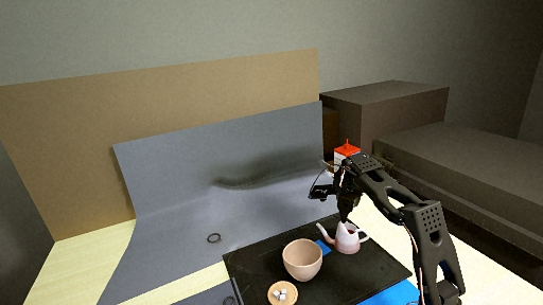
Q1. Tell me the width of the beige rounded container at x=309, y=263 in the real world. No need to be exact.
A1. The true width of the beige rounded container at x=309, y=263 is 0.08 meters.

